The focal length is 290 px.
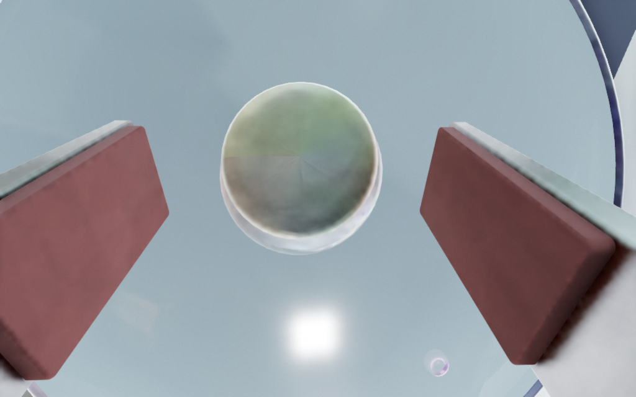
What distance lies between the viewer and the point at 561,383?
0.038 m

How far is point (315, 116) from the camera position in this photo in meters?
0.062

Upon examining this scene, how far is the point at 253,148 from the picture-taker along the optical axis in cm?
6.2

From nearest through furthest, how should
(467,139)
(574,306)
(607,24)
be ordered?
(574,306) < (467,139) < (607,24)

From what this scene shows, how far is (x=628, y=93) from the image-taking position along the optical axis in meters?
0.167

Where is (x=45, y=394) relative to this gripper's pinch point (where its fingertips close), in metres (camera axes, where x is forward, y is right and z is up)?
(0.066, -0.123, -0.098)

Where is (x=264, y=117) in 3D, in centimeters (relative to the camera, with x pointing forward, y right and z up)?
(6.2, -1.1, 1.7)

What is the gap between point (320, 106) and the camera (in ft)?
0.205

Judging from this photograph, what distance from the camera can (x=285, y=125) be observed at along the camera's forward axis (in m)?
0.062

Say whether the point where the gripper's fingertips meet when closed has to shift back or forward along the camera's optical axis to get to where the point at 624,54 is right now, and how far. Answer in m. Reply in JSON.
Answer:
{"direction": "forward", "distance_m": 0.089}

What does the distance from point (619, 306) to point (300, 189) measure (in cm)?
4.9

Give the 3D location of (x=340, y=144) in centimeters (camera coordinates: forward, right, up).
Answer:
(6.2, 0.5, 1.2)

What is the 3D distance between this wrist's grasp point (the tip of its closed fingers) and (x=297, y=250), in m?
0.043

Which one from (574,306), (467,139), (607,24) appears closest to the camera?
(574,306)

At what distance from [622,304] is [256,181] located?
0.056 metres

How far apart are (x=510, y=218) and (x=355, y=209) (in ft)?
0.105

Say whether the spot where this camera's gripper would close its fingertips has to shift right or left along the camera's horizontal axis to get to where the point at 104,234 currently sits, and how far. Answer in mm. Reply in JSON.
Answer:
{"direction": "left", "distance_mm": 32}

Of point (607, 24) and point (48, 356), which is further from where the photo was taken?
point (607, 24)

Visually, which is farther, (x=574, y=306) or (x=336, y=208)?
(x=336, y=208)

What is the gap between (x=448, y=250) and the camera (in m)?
0.062

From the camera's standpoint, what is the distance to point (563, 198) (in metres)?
0.038

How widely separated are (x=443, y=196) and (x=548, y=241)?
28 mm

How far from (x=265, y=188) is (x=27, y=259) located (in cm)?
3.7

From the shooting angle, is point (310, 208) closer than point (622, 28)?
Yes

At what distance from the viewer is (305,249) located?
4.11 inches

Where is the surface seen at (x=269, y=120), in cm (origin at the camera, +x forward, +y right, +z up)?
(6.2, -1.0, 1.6)

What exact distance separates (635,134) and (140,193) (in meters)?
0.246
